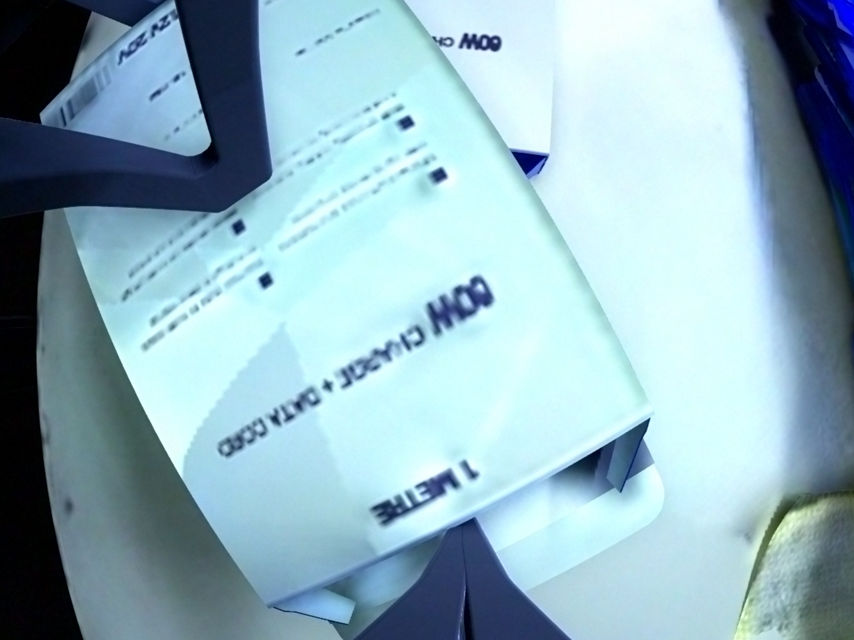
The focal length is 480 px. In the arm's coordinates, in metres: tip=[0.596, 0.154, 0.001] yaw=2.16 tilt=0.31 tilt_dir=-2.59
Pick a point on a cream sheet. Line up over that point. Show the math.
Cream sheet: at (851, 613)
Spot straight below the gripper: (464, 521)
Gap right in the image ≈ 0.211 m
Gap up in the image ≈ -0.094 m
Image right, in the arm's axes = (cos(yaw), sin(yaw)) = (cos(2.16), sin(2.16)) = (-0.556, 0.831)
Image up, in the arm's axes = (-sin(yaw), cos(yaw)) = (-0.831, -0.556)
Move = gap right × image right + gap up × image up = 0.211 × (-0.556, 0.831) + (-0.094) × (-0.831, -0.556) = (-0.039, 0.228) m
Goal = tip + move = (0.596, 0.154) + (-0.039, 0.228) = (0.557, 0.382) m
Length of the move = √((-0.039)² + 0.228²) = 0.231 m
Lined up before the move (within 0.02 m)? 0.231 ≥ 0.02, so no
